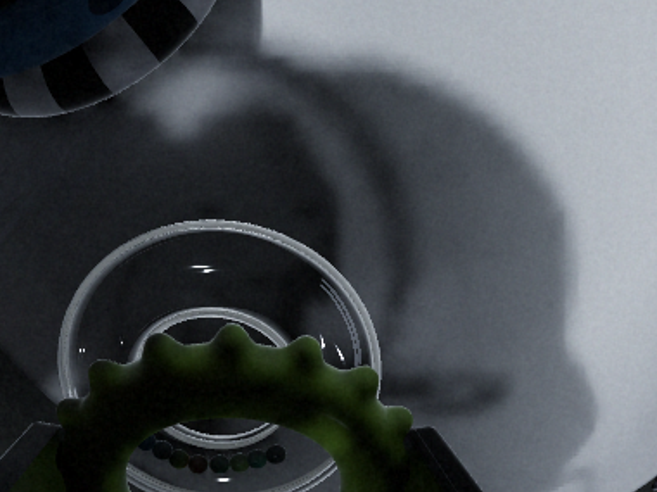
Depth of the surface at [66, 180] from the viewer in cm? Roughly 9.1cm
Is the surface at [197, 80] nearer the camera than the yellow green ring @ [270, 372] is? (yes/no) No
Would the surface at [360, 246] be more than 20cm from the camera in this shot? (yes/no) No
Answer this for the image: the surface at [612, 47] closer to the camera than the surface at [260, 35]? (yes/no) No
I want to know how far the surface at [284, 201] is from the camera. Measure in cm. Roughly 10.3cm
The surface at [260, 35] and the yellow green ring @ [270, 372]: distance in cm? Roughly 8.7cm
Estimate the real-world distance between the surface at [120, 220] and the surface at [284, 201]. Measure in cm. Roughly 4.5cm
